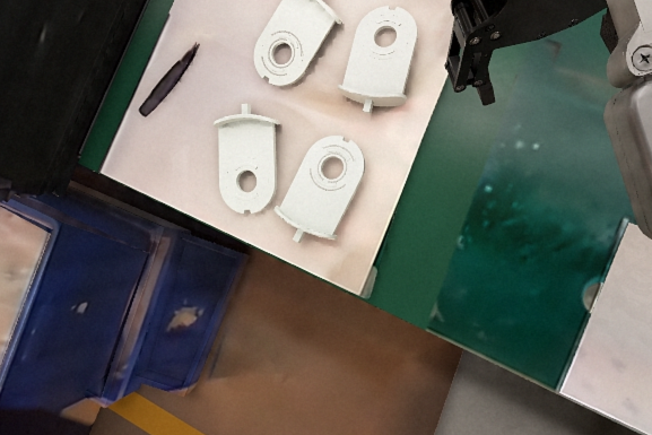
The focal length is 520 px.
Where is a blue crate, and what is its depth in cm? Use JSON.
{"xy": [191, 333], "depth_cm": 125.3}
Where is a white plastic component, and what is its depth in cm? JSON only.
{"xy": [293, 22], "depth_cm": 45.6}
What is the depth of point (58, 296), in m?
0.934
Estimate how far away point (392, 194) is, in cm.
42.7
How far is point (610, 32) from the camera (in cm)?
28.5
